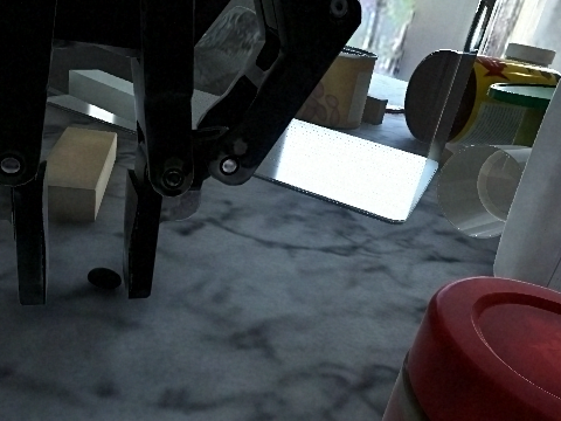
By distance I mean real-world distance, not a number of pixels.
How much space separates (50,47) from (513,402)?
109 millimetres

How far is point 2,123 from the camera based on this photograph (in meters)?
0.113

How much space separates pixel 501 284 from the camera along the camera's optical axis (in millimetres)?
95

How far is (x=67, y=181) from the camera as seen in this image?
0.193 metres

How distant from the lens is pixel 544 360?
7.7cm

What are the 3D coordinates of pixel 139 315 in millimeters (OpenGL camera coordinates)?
(-43, -32, -151)

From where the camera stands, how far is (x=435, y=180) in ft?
1.120

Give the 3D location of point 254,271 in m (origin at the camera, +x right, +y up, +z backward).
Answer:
(-0.010, -0.023, -0.187)

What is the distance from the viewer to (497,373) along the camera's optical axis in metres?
0.070

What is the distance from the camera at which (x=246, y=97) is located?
15.5cm

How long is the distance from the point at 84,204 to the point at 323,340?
10.7 cm

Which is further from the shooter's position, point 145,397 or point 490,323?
point 145,397

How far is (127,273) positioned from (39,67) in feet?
0.211

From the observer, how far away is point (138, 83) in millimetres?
129

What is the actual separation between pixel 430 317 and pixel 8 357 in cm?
10.7

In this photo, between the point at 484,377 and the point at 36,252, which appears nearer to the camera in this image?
the point at 484,377

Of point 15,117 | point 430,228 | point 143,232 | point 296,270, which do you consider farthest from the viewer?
point 430,228
